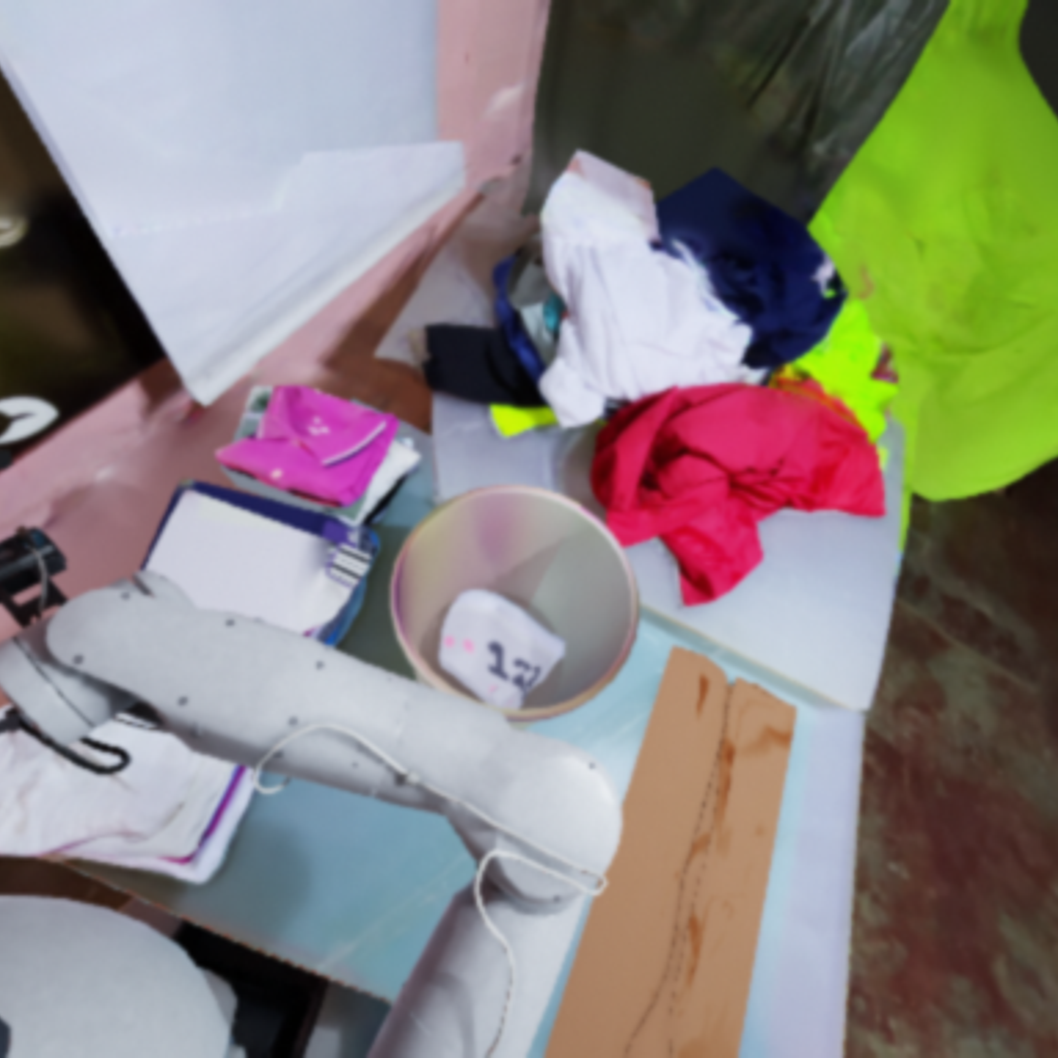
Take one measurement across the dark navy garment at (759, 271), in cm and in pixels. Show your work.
Actual size ≈ 40.0 cm
Endpoints: (695, 179), (813, 349)
Size in pixels = √((813 - 695)² + (349 - 179)²) = 207 px
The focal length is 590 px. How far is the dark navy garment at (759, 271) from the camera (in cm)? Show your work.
Depth = focal length × actual size / size in pixels = 590 × 40.0 / 207 = 114.0 cm
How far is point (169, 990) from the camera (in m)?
0.378
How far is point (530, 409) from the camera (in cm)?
111.9
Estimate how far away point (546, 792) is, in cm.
38.9
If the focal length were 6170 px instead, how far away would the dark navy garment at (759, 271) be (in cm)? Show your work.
Depth = focal length × actual size / size in pixels = 6170 × 40.0 / 207 = 1192.3 cm
